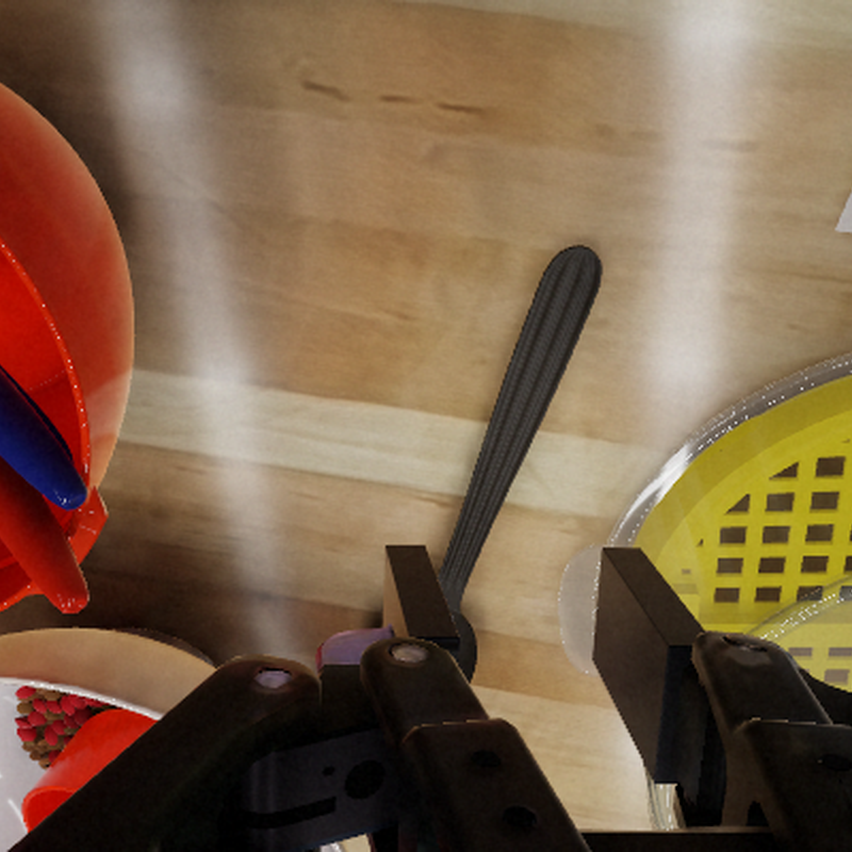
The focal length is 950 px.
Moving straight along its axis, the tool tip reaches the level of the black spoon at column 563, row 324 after 0.085 m.
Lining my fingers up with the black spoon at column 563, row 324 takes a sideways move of 0.028 m right.
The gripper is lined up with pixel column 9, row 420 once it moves 0.096 m left and 0.025 m up.
